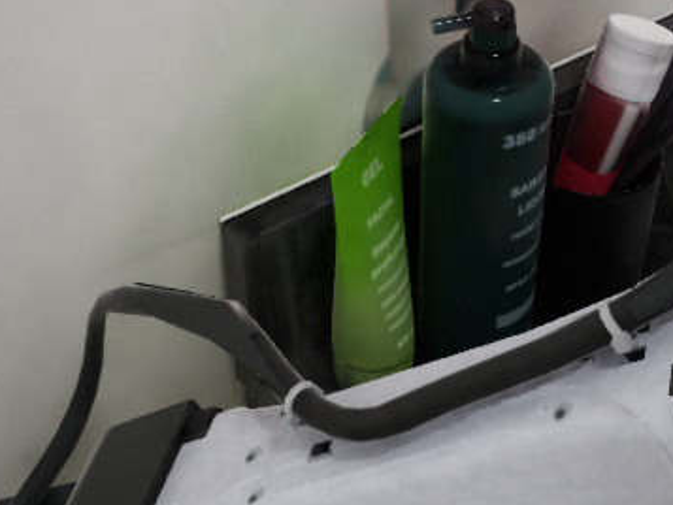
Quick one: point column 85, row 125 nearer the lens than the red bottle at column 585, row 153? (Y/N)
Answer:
Y
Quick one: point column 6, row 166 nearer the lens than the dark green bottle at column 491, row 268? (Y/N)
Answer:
Y
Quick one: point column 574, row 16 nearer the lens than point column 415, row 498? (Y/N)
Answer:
N
